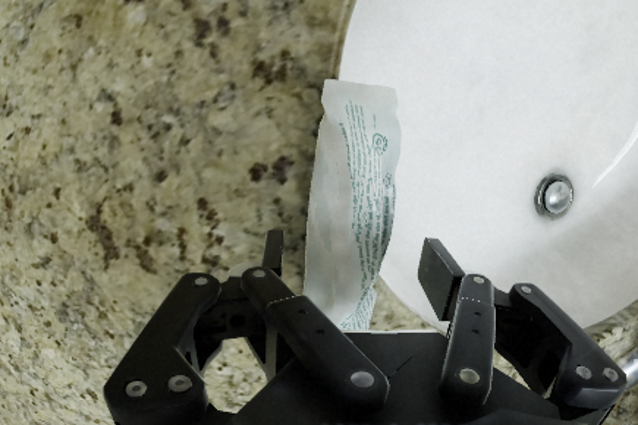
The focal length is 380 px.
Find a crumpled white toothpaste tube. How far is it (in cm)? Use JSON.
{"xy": [367, 192], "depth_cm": 14.5}
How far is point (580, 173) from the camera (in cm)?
32.4
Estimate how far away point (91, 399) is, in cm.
23.8
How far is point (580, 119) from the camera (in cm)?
29.6
